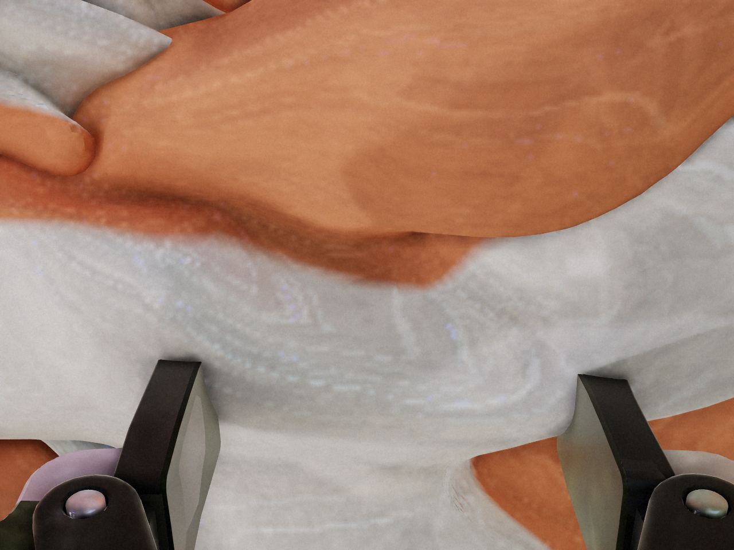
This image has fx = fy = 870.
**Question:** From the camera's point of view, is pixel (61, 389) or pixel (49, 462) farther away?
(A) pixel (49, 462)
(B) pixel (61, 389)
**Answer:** (B)

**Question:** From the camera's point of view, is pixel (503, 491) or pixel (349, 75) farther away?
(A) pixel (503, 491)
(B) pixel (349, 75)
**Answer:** (A)

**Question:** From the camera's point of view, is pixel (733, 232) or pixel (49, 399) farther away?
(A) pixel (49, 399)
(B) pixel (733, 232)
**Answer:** (A)

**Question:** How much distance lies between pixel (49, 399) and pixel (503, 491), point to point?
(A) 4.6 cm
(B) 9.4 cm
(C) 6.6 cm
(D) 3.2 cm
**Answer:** (B)

